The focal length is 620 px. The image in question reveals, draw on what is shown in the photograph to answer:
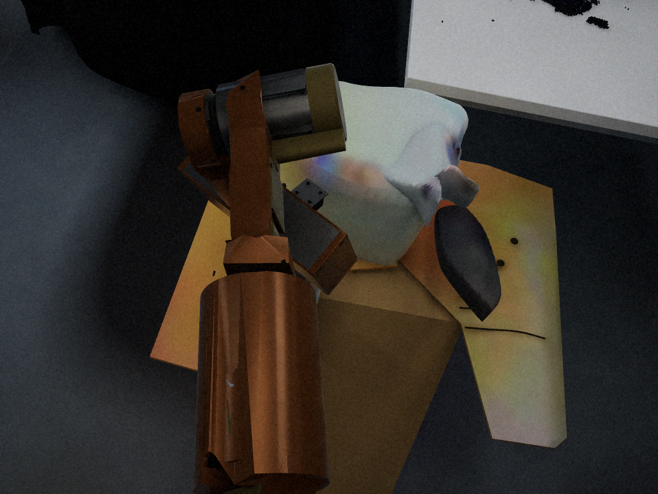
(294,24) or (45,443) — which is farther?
(294,24)

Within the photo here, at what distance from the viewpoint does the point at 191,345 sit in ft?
2.260

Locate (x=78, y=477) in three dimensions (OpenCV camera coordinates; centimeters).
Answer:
(-45.8, 42.1, 112.9)

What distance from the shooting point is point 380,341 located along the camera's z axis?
0.798m

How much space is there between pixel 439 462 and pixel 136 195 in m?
0.927

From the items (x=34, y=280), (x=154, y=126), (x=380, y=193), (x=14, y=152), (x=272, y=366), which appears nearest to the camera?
(x=272, y=366)

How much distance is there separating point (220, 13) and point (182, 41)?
13.7cm

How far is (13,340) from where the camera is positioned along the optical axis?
1.259 meters

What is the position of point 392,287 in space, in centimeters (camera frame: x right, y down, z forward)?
(8.0, 5.2, 78.1)

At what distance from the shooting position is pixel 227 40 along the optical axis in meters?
1.501

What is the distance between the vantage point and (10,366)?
1228 millimetres

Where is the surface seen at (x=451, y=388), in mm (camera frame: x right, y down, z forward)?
(264, 304, 1332)

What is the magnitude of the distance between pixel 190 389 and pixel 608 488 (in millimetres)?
872

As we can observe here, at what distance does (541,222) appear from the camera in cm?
87.1

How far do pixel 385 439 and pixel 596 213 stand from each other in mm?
1068

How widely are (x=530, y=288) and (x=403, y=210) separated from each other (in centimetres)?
23.8

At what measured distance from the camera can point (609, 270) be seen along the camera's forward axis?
157.9 centimetres

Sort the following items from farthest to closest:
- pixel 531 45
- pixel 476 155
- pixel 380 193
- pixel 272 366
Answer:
pixel 476 155
pixel 531 45
pixel 380 193
pixel 272 366

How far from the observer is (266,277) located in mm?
292

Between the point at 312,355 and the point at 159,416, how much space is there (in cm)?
102.1

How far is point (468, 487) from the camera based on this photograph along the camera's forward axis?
3.988ft

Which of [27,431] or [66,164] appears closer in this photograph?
[27,431]

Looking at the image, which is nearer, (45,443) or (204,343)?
(204,343)
